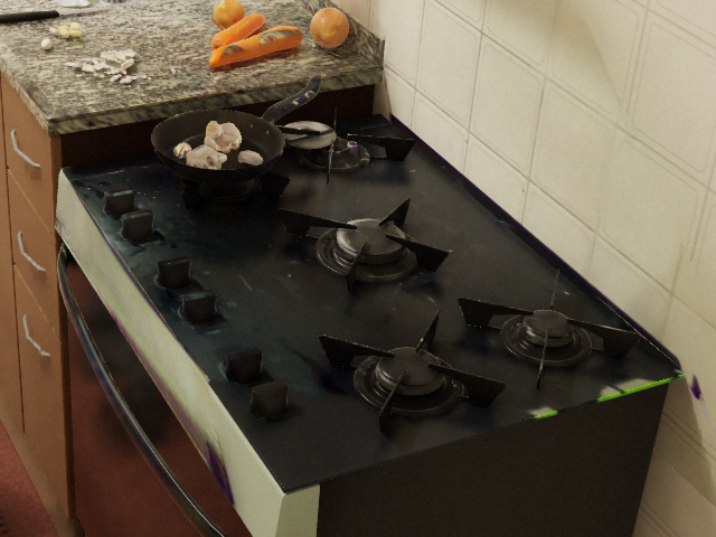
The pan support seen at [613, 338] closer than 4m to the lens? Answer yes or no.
Yes
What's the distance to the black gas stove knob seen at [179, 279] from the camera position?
1.71m
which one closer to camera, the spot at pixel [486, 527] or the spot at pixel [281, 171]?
The spot at pixel [486, 527]
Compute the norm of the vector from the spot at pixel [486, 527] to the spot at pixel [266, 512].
0.30m
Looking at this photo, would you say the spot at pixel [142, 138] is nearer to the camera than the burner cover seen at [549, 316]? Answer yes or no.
No
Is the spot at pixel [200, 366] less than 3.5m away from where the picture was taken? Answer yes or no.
Yes
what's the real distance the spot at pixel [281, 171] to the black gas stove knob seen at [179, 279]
0.34m
